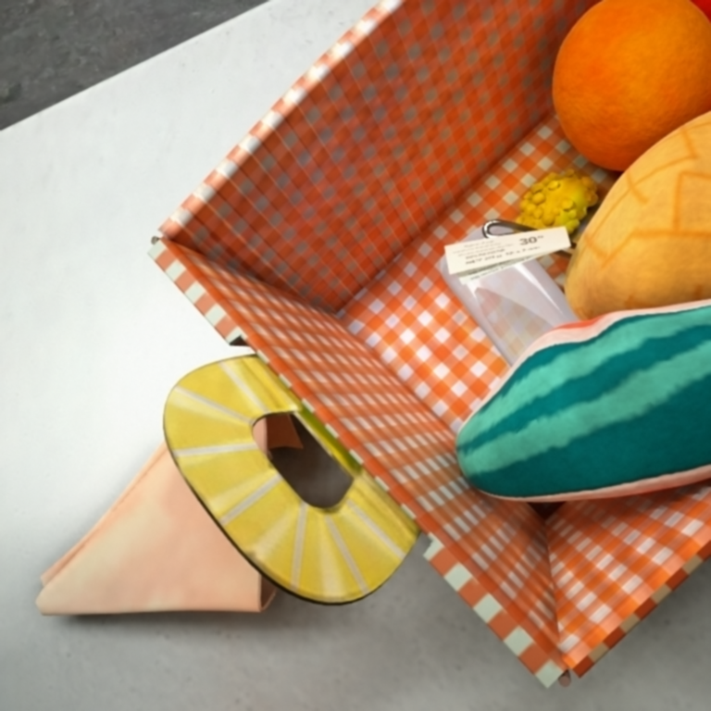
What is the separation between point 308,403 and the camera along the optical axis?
0.634ft

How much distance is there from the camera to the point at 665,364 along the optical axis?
16.5cm

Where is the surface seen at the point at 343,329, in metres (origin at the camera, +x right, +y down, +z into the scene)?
(-0.005, -0.012, 0.284)

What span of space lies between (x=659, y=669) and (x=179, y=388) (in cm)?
20.5

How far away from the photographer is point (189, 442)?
0.17 m

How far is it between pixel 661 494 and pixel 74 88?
5.385 feet

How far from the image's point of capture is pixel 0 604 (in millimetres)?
308

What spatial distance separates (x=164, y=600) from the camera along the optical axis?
24.8 centimetres

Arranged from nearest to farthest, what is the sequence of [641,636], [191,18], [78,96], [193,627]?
[641,636] < [193,627] < [78,96] < [191,18]

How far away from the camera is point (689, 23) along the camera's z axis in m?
0.22

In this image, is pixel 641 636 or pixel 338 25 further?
pixel 338 25

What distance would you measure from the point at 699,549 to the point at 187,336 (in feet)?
0.77

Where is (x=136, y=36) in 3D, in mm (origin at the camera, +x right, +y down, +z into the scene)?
(-503, -733, 1495)

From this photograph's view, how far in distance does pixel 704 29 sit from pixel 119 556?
29.0cm

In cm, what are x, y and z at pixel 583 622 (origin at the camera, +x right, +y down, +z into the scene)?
(5.9, 6.9, 16.9)

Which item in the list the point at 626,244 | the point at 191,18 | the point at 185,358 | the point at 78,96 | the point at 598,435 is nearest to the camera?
the point at 598,435

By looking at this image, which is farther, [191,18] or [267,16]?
[191,18]

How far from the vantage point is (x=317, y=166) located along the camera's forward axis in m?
0.23

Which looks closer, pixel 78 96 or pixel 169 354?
pixel 169 354

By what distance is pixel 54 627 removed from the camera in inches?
11.81

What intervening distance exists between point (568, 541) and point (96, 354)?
0.24 meters

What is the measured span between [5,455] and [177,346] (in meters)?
0.10

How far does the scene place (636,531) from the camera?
18.8 cm
